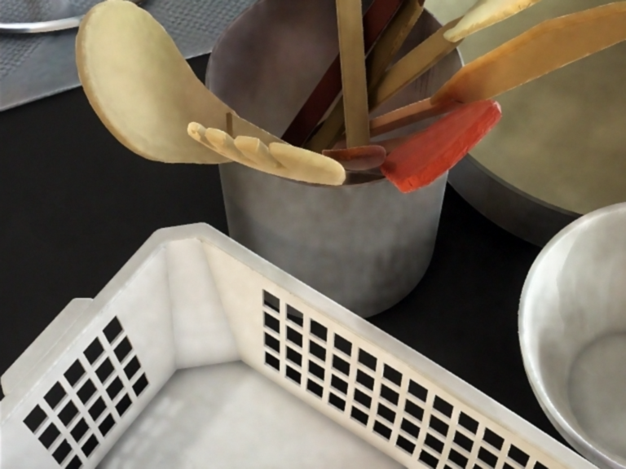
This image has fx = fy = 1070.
depth reading for the white plastic basket located at (202,397): 0.606 m
depth reading for the wooden utensil located at (386,49): 0.562 m
depth reading for the red spatula located at (416,153): 0.470 m
